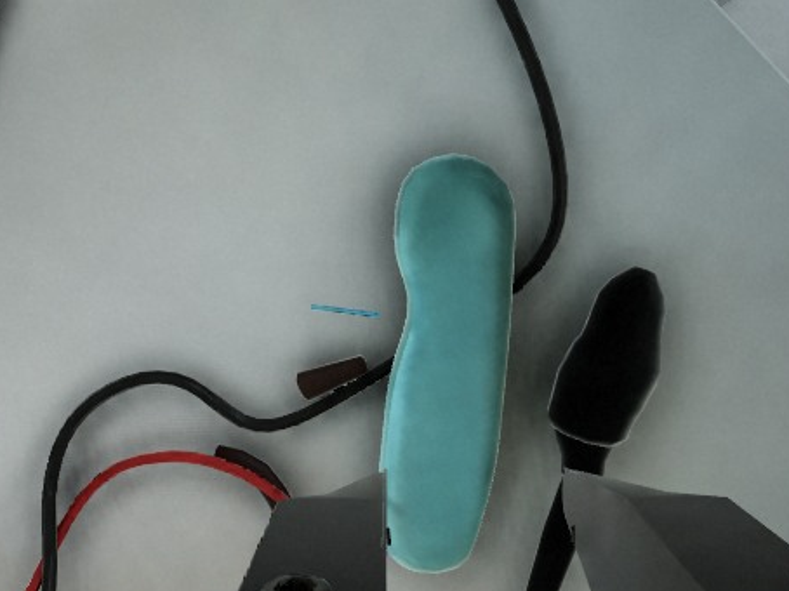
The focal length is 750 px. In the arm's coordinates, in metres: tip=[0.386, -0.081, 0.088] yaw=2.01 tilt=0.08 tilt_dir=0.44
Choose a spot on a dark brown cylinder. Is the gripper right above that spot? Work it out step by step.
Dark brown cylinder: at (318, 378)
Spot straight below the gripper: (452, 405)
Error right in the image ≈ -0.030 m
Error up in the image ≈ 0.002 m
Image right, in the arm's axes = (cos(yaw), sin(yaw)) = (cos(2.01), sin(2.01)) = (-0.425, 0.905)
Image up, in the arm's axes = (-sin(yaw), cos(yaw)) = (-0.905, -0.425)
Move = error right · image right + error up · image up = -0.030 · (-0.425, 0.905) + 0.002 · (-0.905, -0.425) = (0.011, -0.028) m
New position = tip + move = (0.386, -0.081) + (0.011, -0.028) = (0.397, -0.109) m
Length of the move = √(0.011² + (-0.028)²) = 0.030 m
Lined up (within 0.02 m)? 0.030 ≥ 0.02, so no
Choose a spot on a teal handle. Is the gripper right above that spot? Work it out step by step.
Teal handle: at (449, 211)
Spot straight below the gripper: (452, 405)
Error right in the image ≈ -0.001 m
Error up in the image ≈ 0.042 m
Image right, in the arm's axes = (cos(yaw), sin(yaw)) = (cos(2.01), sin(2.01)) = (-0.425, 0.905)
Image up, in the arm's axes = (-sin(yaw), cos(yaw)) = (-0.905, -0.425)
Move = error right · image right + error up · image up = -0.001 · (-0.425, 0.905) + 0.042 · (-0.905, -0.425) = (-0.038, -0.019) m
New position = tip + move = (0.386, -0.081) + (-0.038, -0.019) = (0.348, -0.100) m
Length of the move = √((-0.038)² + (-0.019)²) = 0.042 m
Lined up (within 0.02 m)? 0.042 ≥ 0.02, so no
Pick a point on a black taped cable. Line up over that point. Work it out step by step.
Black taped cable: at (626, 353)
Spot straight below the gripper: (452, 405)
Error right in the image ≈ 0.036 m
Error up in the image ≈ 0.012 m
Image right, in the arm's axes = (cos(yaw), sin(yaw)) = (cos(2.01), sin(2.01)) = (-0.425, 0.905)
Image up, in the arm's axes = (-sin(yaw), cos(yaw)) = (-0.905, -0.425)
Move = error right · image right + error up · image up = 0.036 · (-0.425, 0.905) + 0.012 · (-0.905, -0.425) = (-0.026, 0.027) m
New position = tip + move = (0.386, -0.081) + (-0.026, 0.027) = (0.360, -0.054) m
Length of the move = √((-0.026)² + 0.027²) = 0.037 m
Already lined up (within 0.02 m)? 0.037 ≥ 0.02, so no
